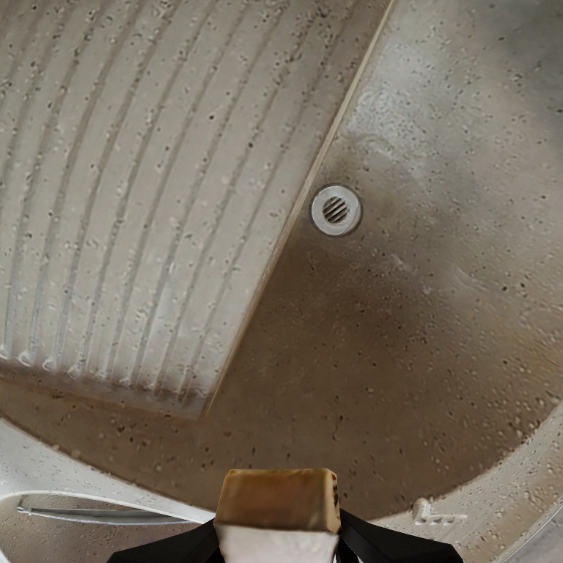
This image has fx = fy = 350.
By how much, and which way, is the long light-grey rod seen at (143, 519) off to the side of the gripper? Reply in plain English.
Maybe 7.8 in left.

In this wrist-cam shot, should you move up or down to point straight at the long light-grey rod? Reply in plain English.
Shift down, then it points at the long light-grey rod.

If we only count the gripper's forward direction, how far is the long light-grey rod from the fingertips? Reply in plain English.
11.0 in from the fingertips.

